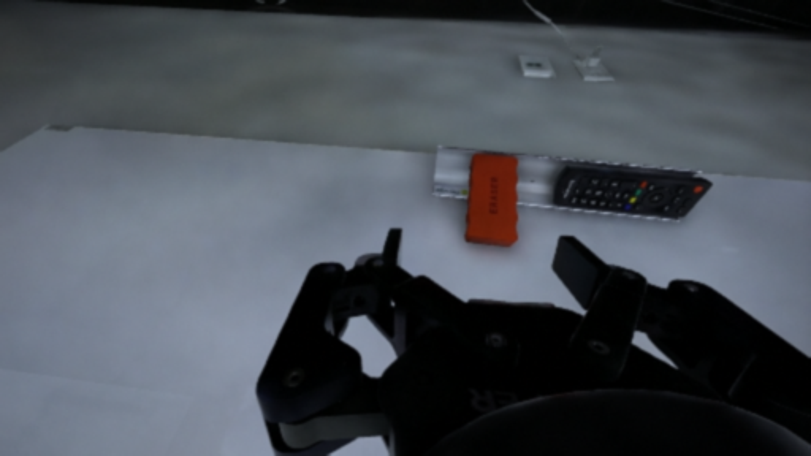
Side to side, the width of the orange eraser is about 55 mm.
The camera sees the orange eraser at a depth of 330 mm.
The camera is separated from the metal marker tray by 380 mm.
